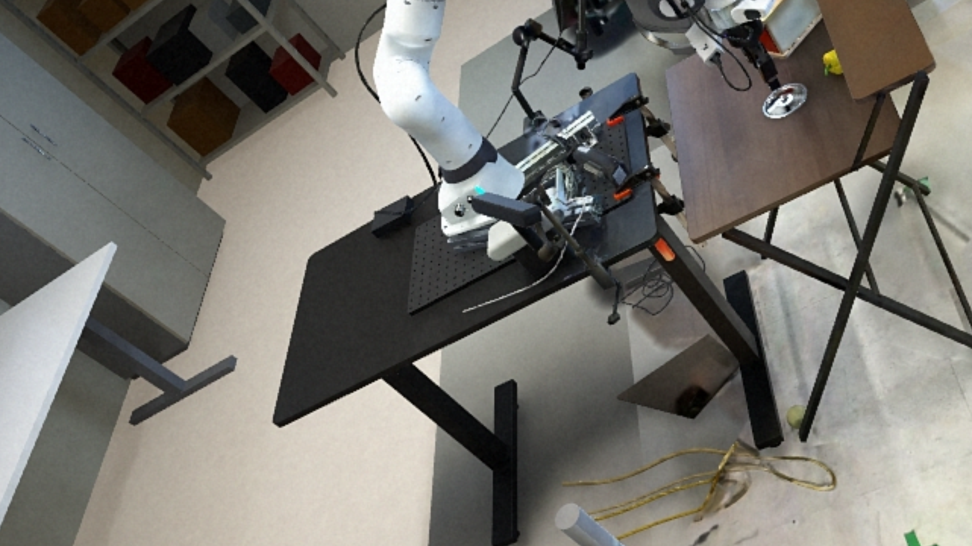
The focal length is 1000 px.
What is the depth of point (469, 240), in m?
2.254
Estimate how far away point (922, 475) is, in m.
2.232
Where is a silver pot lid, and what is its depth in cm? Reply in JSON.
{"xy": [792, 91], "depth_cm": 210.1}
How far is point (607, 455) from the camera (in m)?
2.814
